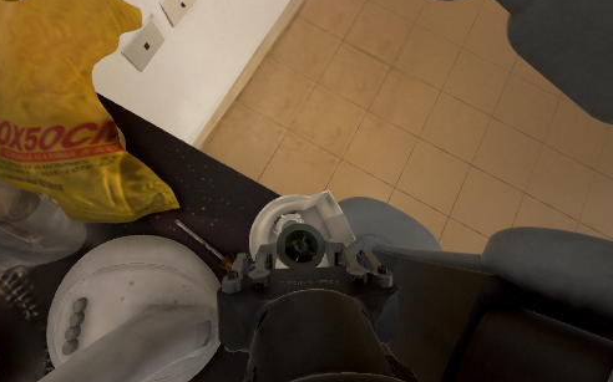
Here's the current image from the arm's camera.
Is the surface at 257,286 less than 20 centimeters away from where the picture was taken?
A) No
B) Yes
B
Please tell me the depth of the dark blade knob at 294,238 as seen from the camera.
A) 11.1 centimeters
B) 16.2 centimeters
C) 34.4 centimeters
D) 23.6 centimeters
D
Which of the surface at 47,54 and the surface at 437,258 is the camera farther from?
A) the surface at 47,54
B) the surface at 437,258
B
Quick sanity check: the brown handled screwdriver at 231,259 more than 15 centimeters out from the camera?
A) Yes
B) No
A
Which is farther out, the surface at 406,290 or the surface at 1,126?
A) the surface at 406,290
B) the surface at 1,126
A
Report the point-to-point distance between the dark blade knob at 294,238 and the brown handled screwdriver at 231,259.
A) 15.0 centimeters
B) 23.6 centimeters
A
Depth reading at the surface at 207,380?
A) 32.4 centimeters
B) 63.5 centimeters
A
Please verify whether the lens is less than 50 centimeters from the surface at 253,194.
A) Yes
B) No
A
